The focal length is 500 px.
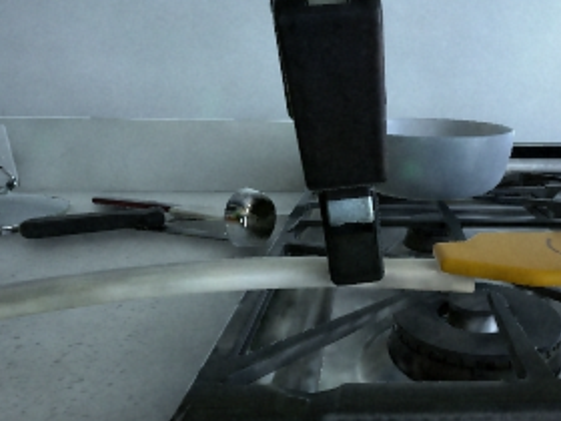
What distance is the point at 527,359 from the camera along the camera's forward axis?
0.631ft

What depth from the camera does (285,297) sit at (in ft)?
1.25

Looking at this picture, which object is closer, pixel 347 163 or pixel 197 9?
pixel 347 163

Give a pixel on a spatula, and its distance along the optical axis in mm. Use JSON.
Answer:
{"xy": [277, 277], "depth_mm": 208}

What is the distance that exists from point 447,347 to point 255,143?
1.756 feet

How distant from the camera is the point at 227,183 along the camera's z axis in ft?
2.57

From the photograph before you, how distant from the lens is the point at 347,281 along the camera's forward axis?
7.74 inches

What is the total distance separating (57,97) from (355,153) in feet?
2.48

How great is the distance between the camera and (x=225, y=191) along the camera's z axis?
78.8 centimetres

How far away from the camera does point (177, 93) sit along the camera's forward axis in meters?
0.79

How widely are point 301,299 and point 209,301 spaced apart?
6.8 cm

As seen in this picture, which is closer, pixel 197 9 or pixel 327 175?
pixel 327 175

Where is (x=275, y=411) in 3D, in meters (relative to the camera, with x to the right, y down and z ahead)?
(-0.001, 0.075, 0.182)

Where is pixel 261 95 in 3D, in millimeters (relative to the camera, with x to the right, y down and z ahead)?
(-16, -161, 769)

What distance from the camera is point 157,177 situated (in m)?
0.80

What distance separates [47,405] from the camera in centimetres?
27.9
